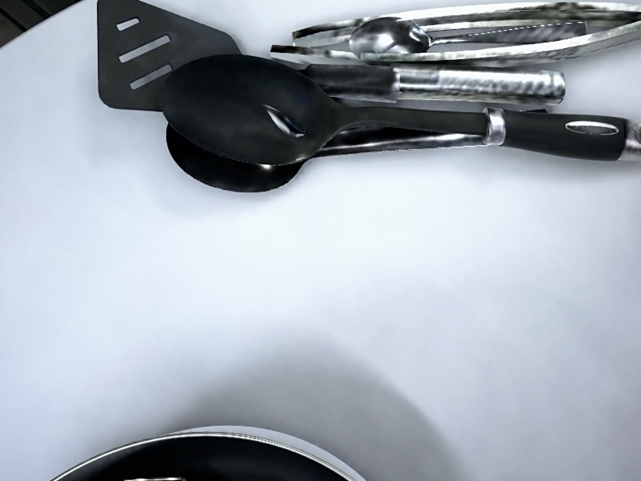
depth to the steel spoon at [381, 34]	0.440 meters
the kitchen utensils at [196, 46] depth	0.424 meters
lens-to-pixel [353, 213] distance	0.425 meters
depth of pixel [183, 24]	0.422 meters
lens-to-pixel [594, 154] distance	0.417 meters
